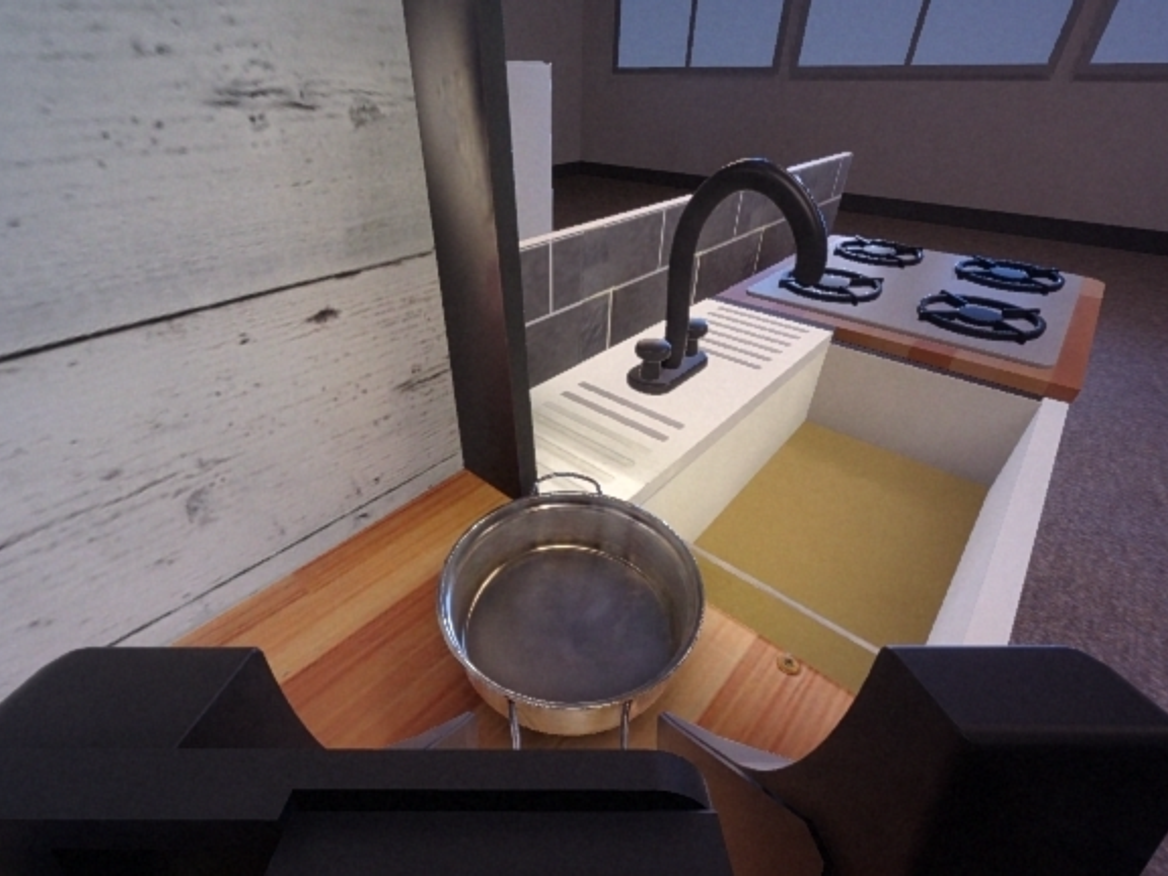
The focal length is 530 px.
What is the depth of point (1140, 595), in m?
0.86
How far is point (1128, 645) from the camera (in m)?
0.79
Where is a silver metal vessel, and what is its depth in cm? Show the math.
Location: (518, 593)
Edges: (496, 709), (634, 505)
Size in the image = √((634 − 496)² + (709 − 505)²) = 246 px
True size ≈ 9.6 cm
Depth = focal length × true size / size in the image = 530 × 9.6 / 246 = 20.7 cm
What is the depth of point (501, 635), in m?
0.21
